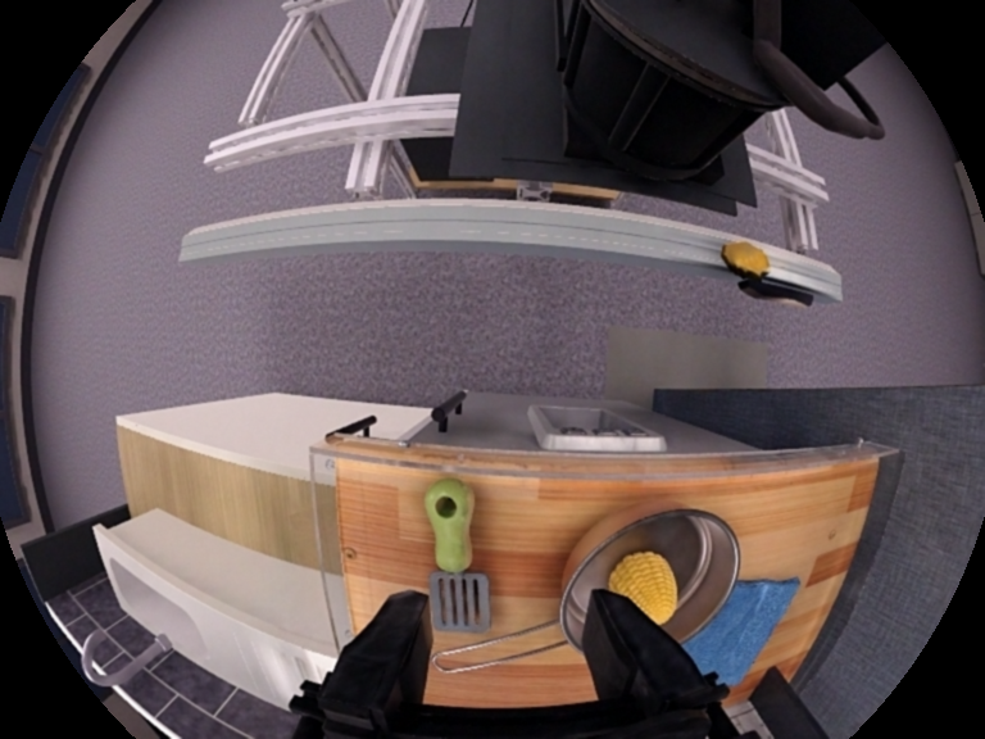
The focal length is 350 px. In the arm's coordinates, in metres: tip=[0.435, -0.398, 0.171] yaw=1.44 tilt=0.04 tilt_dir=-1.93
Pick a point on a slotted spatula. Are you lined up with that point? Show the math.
Slotted spatula: pixel (453, 526)
Going straight down, the gripper lands at: (508, 520)
Offset right in the image ≈ -0.025 m
Offset up in the image ≈ 0.006 m
Image right, in the arm's axes = (cos(yaw), sin(yaw)) = (cos(1.44), sin(1.44)) = (0.130, 0.991)
Image up, in the arm's axes = (-sin(yaw), cos(yaw)) = (-0.991, 0.130)
Move = offset right × image right + offset up × image up = -0.025 × (0.130, 0.991) + 0.006 × (-0.991, 0.130) = (-0.009, -0.024) m
Goal = tip + move = (0.435, -0.398) + (-0.009, -0.024) = (0.426, -0.422) m
Length of the move = √((-0.009)² + (-0.024)²) = 0.026 m
Lined up (within 0.02 m)? 0.026 ≥ 0.02, so no
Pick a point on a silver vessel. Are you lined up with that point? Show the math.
Silver vessel: pixel (688, 539)
Going straight down, the gripper lands at: (508, 520)
Offset right in the image ≈ 0.100 m
Offset up in the image ≈ -0.019 m
Image right, in the arm's axes = (cos(yaw), sin(yaw)) = (cos(1.44), sin(1.44)) = (0.130, 0.991)
Image up, in the arm's axes = (-sin(yaw), cos(yaw)) = (-0.991, 0.130)
Move = offset right × image right + offset up × image up = 0.100 × (0.130, 0.991) + (-0.019) × (-0.991, 0.130) = (0.032, 0.097) m
Goal = tip + move = (0.435, -0.398) + (0.032, 0.097) = (0.467, -0.301) m
Length of the move = √(0.032² + 0.097²) = 0.102 m
Lined up (within 0.02 m)? 0.102 ≥ 0.02, so no
